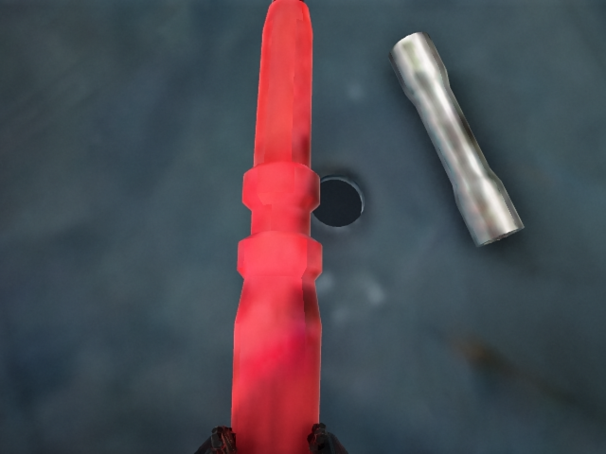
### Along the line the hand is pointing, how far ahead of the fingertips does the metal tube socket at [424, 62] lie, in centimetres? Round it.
10 centimetres along the approach axis.

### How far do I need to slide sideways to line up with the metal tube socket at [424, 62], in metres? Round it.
Around 0.05 metres to the right.

